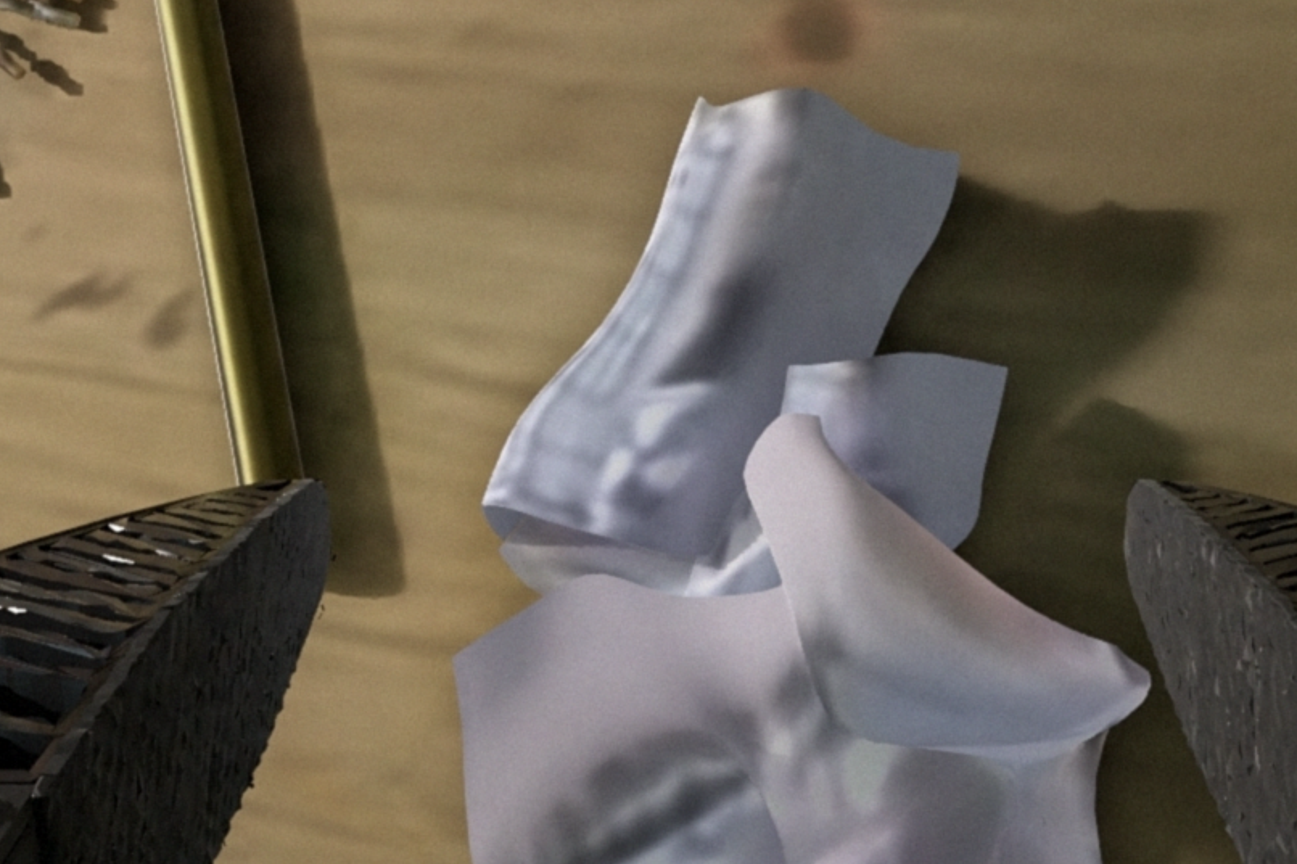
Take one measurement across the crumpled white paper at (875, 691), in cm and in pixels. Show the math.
Physical size ~ 7.9 cm
Edges: (462, 722), (1148, 672)
Apparent size = sqrt((1148 - 462)**2 + (722 - 672)**2) = 688 px
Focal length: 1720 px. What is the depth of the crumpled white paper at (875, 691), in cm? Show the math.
Depth = focal length * physical size / apparent size = 1720 * 7.9 / 688 = 19.8 cm
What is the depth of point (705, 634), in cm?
20.8
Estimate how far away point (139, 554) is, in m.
0.152
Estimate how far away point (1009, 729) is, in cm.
19.5
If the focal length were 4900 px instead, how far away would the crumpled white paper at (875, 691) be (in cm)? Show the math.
Depth = focal length * physical size / apparent size = 4900 * 7.9 / 688 = 56.3 cm
